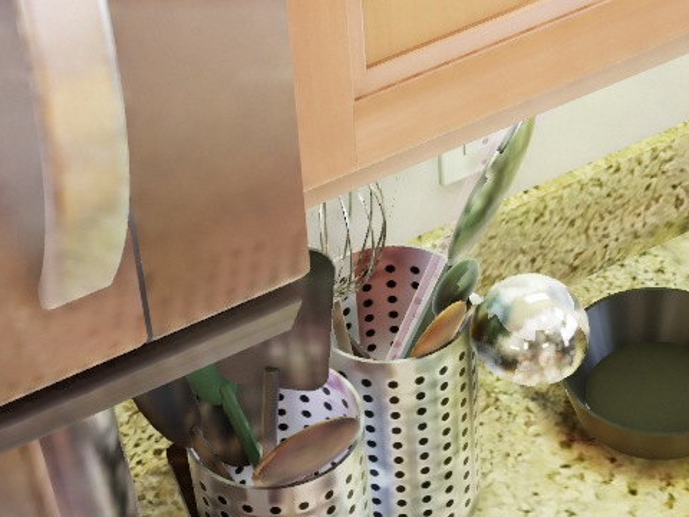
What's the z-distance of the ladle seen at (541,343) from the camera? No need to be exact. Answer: About 1.4m.
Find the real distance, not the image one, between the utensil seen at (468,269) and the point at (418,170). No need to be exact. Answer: approx 0.2m
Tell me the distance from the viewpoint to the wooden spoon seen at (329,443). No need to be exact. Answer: Close to 1.3m.
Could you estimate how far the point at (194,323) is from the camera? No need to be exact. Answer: Approximately 1.0m.
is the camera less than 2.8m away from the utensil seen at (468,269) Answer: yep
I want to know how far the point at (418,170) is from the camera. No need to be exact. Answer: Close to 1.6m.
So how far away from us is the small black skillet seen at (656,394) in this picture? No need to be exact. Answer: 1.6m or so.
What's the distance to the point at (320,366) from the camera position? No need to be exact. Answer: Roughly 1.3m.
